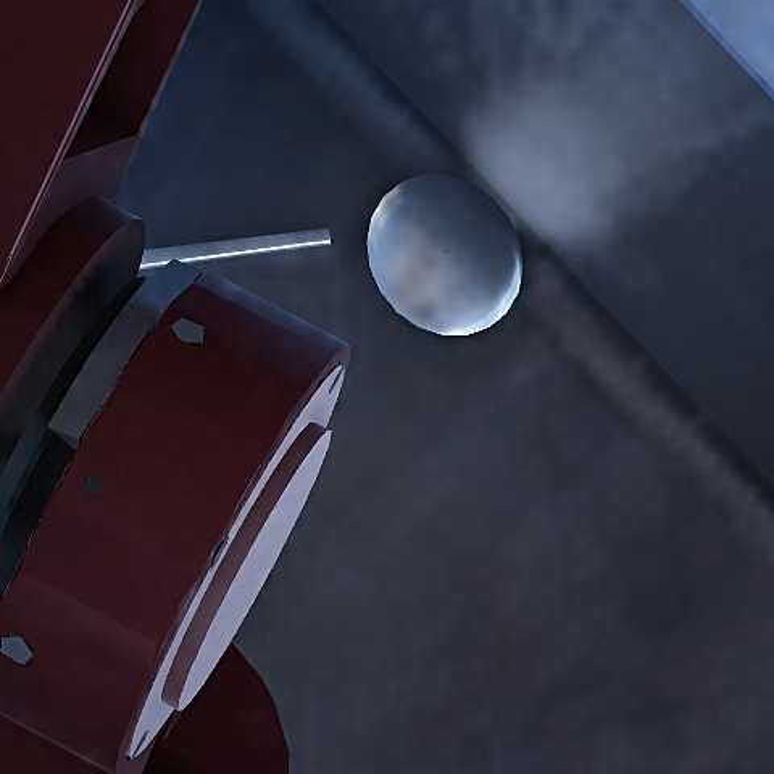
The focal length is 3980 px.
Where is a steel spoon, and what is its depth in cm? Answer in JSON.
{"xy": [444, 247], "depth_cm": 67.9}
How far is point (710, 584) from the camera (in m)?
0.679
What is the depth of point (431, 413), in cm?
68.0
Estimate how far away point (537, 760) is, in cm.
67.1
